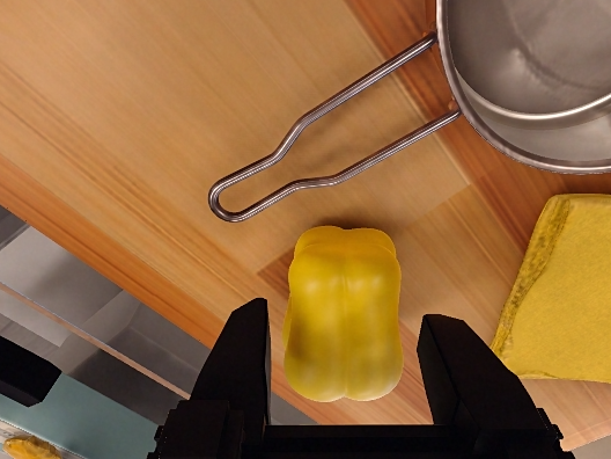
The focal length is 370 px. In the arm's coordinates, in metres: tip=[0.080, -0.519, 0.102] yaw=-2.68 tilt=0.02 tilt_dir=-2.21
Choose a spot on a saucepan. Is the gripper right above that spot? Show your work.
Saucepan: at (598, 74)
Spot straight below the gripper: (339, 274)
Error right in the image: about 0.082 m
Error up in the image: about 0.079 m
Image right, in the arm's axes = (cos(yaw), sin(yaw)) = (cos(-2.68), sin(-2.68)) = (-0.895, -0.445)
Image up, in the arm's axes = (-sin(yaw), cos(yaw)) = (0.445, -0.895)
Move = error right * image right + error up * image up = 0.082 * (-0.895, -0.445) + 0.079 * (0.445, -0.895) = (-0.038, -0.107) m
Target = tip + move = (0.080, -0.519) + (-0.038, -0.107) = (0.042, -0.626) m
Length of the move = sqrt((-0.038)^2 + (-0.107)^2) = 0.114 m
Lined up (within 0.02 m)? 0.114 >= 0.02, so no
